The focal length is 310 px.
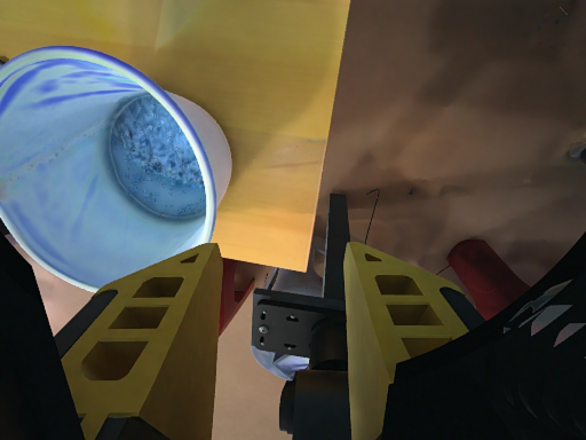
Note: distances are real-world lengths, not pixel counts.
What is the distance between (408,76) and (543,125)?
1.070 ft

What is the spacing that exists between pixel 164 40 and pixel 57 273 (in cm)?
21.6

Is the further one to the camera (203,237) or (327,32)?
(327,32)

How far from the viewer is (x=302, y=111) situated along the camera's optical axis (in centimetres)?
28.2

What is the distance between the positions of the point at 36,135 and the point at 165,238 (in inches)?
4.94

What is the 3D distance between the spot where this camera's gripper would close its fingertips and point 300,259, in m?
0.233

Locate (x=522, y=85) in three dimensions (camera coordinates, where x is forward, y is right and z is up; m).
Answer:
(0.674, 0.503, 0.295)

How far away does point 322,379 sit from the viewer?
0.250 meters

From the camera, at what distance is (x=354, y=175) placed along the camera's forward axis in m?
0.797

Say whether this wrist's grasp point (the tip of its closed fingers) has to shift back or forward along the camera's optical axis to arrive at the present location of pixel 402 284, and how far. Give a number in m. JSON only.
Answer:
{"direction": "back", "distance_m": 0.020}

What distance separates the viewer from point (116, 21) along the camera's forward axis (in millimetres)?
274

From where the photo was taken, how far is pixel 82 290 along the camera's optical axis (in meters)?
1.071

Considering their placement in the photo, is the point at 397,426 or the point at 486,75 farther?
the point at 486,75

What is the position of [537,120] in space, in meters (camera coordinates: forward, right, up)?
(0.695, 0.553, 0.224)

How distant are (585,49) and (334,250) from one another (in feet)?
2.229

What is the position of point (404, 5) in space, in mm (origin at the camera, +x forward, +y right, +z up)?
(648, 235, 452)

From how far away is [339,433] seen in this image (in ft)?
0.728

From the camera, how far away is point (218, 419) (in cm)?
123.5

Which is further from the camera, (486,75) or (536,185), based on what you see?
(536,185)

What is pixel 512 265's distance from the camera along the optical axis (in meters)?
0.830

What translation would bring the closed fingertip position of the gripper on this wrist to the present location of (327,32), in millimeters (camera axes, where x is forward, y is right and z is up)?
(147, 33, 166)

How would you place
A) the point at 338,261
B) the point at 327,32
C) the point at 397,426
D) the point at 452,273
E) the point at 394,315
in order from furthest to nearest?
the point at 452,273 → the point at 338,261 → the point at 327,32 → the point at 394,315 → the point at 397,426

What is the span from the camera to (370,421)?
0.229 feet

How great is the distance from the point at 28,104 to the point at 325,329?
1.054ft

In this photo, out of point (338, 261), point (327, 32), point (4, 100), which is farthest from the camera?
point (338, 261)

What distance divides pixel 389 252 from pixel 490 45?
20.85 inches

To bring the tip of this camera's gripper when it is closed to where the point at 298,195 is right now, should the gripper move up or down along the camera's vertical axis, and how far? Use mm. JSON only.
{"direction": "up", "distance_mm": 35}
